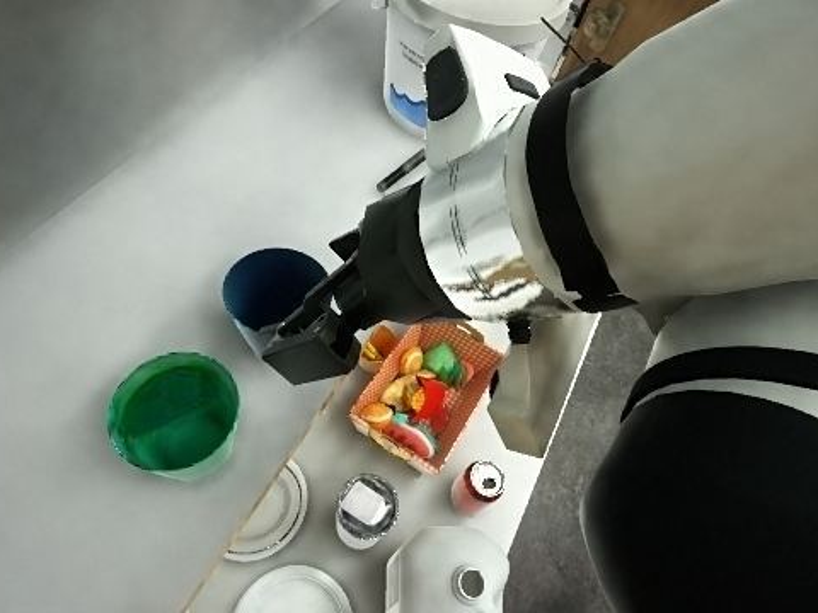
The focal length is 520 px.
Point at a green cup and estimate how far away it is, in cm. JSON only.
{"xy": [166, 404], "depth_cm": 38.2}
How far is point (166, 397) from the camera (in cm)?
37.8
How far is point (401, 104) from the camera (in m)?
0.597
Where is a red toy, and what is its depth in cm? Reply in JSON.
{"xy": [428, 407], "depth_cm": 91.8}
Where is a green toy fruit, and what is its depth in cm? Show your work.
Location: (437, 365)
Edges: (430, 351), (457, 391)
Size in the image = sqrt((457 - 430)**2 + (391 - 351)**2) = 48 px
Real size ~ 9.0 cm
Depth = focal length * real size / size in the image = 520 * 9.0 / 48 = 97.5 cm
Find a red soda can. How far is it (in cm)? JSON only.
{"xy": [476, 477], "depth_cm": 81.0}
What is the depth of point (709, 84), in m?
0.132
